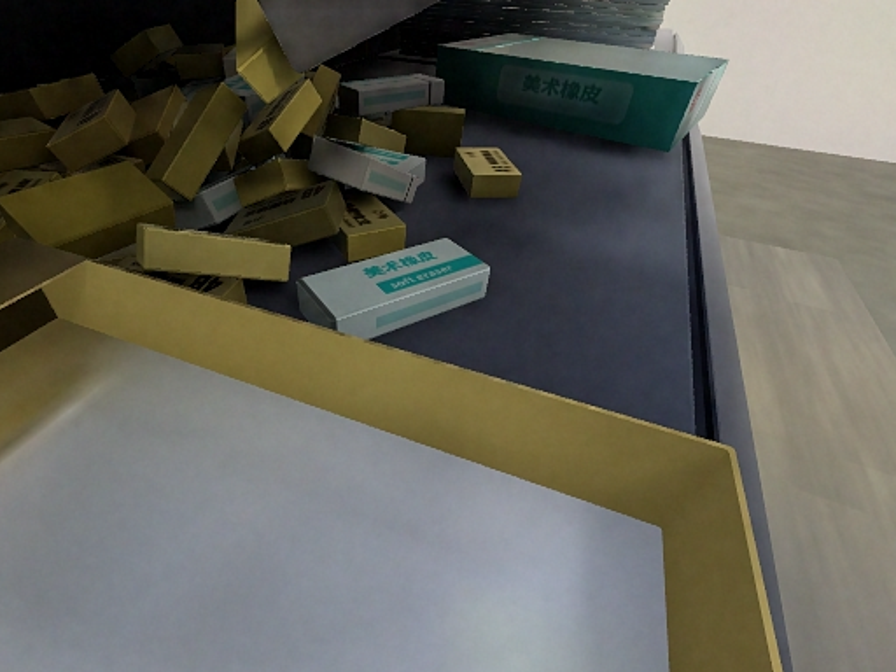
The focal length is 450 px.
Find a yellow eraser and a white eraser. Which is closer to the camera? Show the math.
Yellow eraser: pixel (266, 252), depth ≈ 12.4 cm
White eraser: pixel (420, 95), depth ≈ 22.7 cm
Comparison: 12.4 < 22.7
Closer to the camera: yellow eraser
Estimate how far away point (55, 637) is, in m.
0.066
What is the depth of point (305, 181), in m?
0.156
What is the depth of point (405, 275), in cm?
12.8
